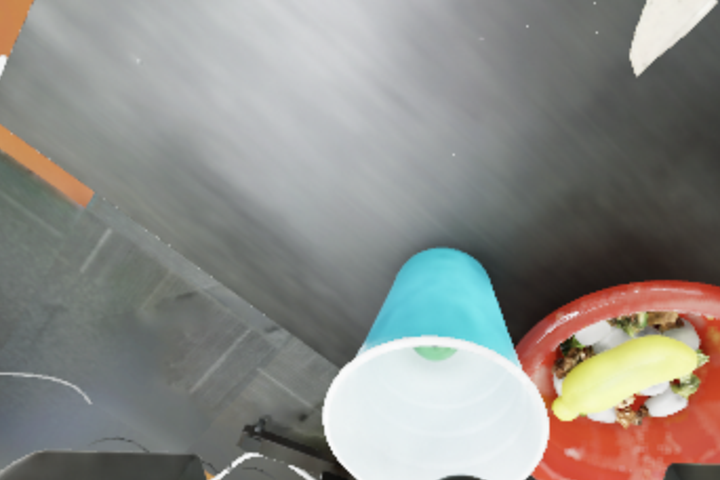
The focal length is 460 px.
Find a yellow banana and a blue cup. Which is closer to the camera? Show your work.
Yellow banana: at (611, 377), depth ≈ 27.3 cm
Blue cup: at (500, 436), depth ≈ 22.5 cm
Comparison: 22.5 < 27.3
Closer to the camera: blue cup
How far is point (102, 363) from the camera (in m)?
1.340
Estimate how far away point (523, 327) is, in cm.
31.1
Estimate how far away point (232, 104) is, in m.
0.265
